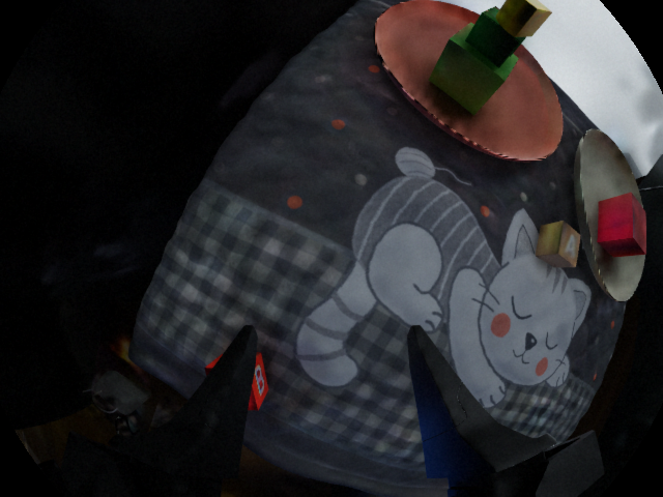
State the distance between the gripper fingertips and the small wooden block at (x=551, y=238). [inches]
7.3
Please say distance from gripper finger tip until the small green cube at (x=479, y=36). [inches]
8.3
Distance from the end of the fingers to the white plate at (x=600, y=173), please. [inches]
13.9
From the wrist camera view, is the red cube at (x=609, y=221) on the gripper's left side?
no
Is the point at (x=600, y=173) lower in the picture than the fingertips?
no
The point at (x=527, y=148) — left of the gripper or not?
no
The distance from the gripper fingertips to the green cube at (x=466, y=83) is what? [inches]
7.8
